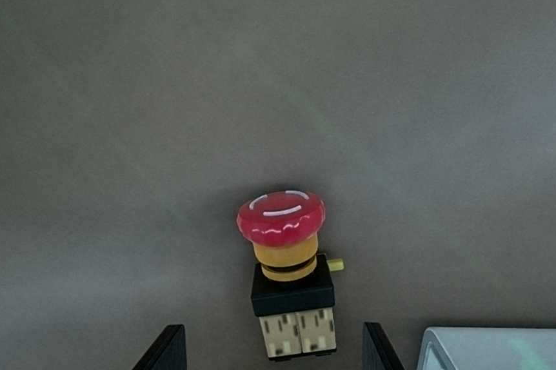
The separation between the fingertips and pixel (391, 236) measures 0.082m.
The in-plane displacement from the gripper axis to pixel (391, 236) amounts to 0.059m right and 0.031m up.
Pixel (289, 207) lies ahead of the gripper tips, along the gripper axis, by 0.015m.
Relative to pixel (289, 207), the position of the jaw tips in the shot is lower.
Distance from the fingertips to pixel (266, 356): 0.079m.
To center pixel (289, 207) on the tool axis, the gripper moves 0.006m right and 0.051m up.
